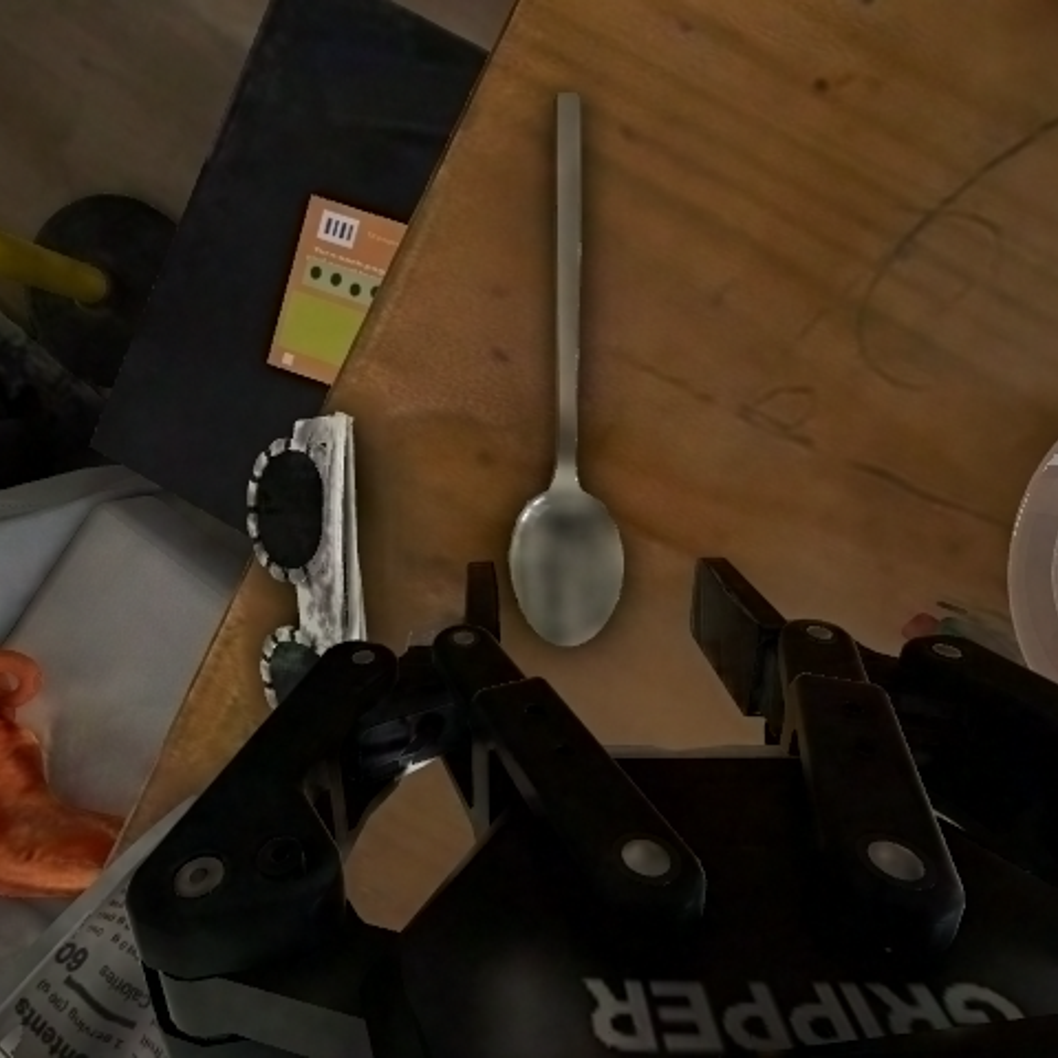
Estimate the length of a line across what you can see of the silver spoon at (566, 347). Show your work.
Actual span ≈ 16.4 cm
Opposite edges: (566, 92), (566, 645)
Span in pixels = 645 − 92 = 553 px
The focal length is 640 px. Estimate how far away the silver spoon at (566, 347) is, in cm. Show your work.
Depth = focal length × actual span ÷ span in pixels = 640 × 16.4 ÷ 553 = 19.0 cm
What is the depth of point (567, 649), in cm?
21.3
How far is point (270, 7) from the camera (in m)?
0.698
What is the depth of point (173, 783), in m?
0.241
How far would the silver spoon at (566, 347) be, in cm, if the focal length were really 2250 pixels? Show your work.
Depth = focal length × actual span ÷ span in pixels = 2250 × 16.4 ÷ 553 = 66.7 cm
